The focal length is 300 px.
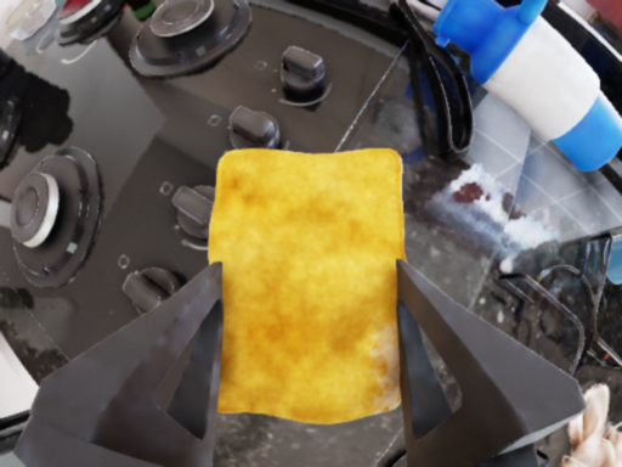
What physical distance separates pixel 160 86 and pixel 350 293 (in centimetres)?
27.0

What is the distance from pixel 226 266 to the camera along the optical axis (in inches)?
3.93

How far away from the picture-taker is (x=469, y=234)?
0.218m

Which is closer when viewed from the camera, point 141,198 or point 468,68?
point 141,198

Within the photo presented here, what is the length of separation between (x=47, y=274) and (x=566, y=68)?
0.483 meters

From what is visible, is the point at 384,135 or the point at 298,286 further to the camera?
the point at 384,135

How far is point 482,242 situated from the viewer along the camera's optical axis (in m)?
0.217

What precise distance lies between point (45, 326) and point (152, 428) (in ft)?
0.900

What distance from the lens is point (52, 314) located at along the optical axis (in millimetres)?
201

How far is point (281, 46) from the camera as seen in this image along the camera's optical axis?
0.815 feet

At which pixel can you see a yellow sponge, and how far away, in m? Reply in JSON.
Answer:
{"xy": [331, 283], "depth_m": 0.099}

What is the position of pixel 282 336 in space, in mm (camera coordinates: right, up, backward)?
(-10, -36, -101)

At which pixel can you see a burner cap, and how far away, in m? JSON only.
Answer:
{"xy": [28, 224], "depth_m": 0.181}

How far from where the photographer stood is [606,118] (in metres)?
0.152

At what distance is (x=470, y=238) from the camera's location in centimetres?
21.7

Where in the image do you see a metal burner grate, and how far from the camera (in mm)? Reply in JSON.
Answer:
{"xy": [603, 344], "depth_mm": 174}

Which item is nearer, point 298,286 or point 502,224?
point 298,286

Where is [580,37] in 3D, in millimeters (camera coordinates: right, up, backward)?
(270, 197, -163)

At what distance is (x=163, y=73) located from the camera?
0.787ft

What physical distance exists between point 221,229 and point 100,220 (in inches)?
7.55
